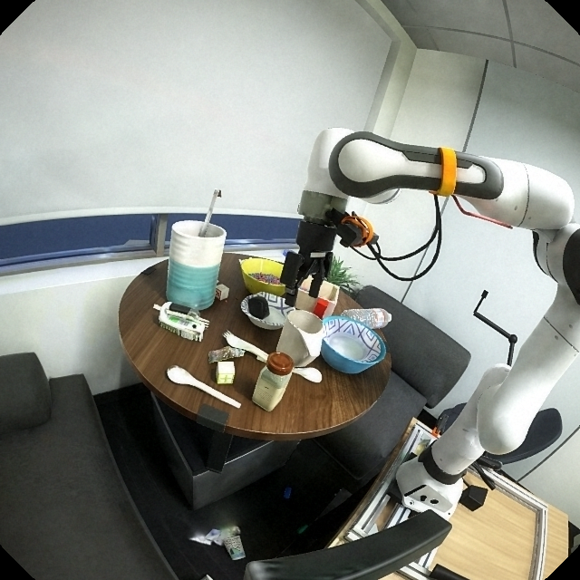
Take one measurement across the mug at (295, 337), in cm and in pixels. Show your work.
Real size ≈ 8.6 cm
Opposite edges: (281, 333), (320, 345)
Size in pixels = √((320 - 281)² + (345 - 333)²) = 41 px
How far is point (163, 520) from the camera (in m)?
0.794
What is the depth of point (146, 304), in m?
0.589
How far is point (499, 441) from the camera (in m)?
0.300
